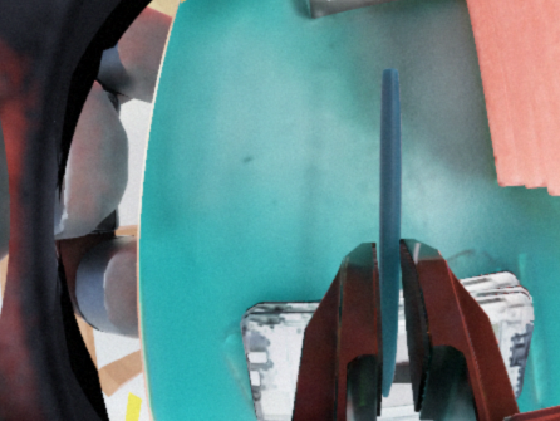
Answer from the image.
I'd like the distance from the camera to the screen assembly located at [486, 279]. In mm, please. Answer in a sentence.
The screen assembly located at [486, 279] appears at a camera distance of 162 mm.

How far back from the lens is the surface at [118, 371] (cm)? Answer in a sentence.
From where the picture was taken, the surface at [118, 371] is about 65.3 cm away.

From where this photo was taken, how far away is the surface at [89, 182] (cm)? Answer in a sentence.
Along the camera's viewing axis, the surface at [89, 182] is 24.8 cm out.

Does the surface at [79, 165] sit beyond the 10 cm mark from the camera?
yes

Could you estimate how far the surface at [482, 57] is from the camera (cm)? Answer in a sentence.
In this image, the depth of the surface at [482, 57] is roughly 15.7 cm.

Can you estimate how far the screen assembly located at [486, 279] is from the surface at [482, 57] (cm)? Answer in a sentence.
As the crow flies, the surface at [482, 57] to the screen assembly located at [486, 279] is 12.6 cm.

